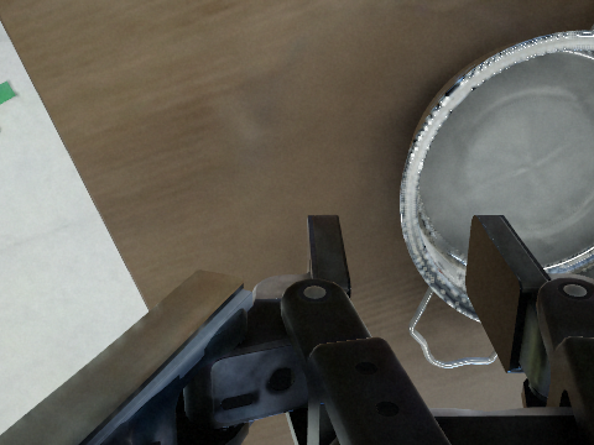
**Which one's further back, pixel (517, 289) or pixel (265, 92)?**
Pixel (265, 92).

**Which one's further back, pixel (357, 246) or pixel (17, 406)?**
Pixel (17, 406).

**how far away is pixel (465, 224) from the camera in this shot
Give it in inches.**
Close to 10 in.

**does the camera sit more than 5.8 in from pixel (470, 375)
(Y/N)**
Y.

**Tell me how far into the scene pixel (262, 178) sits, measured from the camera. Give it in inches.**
Looks like 10 in.

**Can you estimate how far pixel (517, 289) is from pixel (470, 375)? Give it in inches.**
roughly 6 in

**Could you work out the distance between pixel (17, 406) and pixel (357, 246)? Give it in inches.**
Estimated: 42 in.

